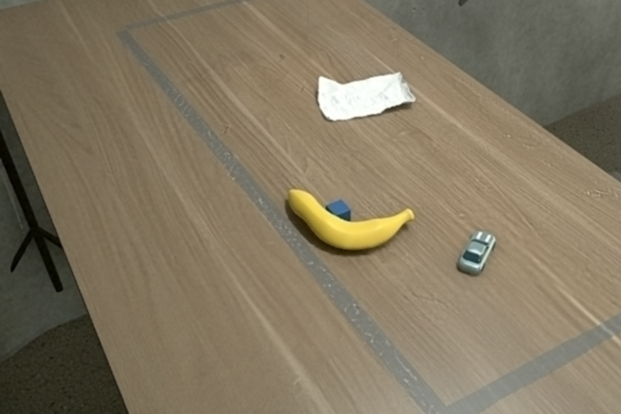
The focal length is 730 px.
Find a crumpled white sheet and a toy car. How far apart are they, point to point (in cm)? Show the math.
Crumpled white sheet: pixel (361, 98), depth ≈ 124.2 cm
Toy car: pixel (472, 256), depth ≈ 91.9 cm
Offset in the image plane ≈ 25.9 cm
Depth offset = 124.2 − 91.9 = 32.3 cm
Straight-line distance = √(offset in the image plane² + depth offset²) = √(25.9² + 32.3²) = 41.4 cm
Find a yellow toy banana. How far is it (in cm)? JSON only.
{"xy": [364, 235], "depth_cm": 93.5}
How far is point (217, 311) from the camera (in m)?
0.872
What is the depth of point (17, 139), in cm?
169.2
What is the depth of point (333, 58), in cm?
135.5
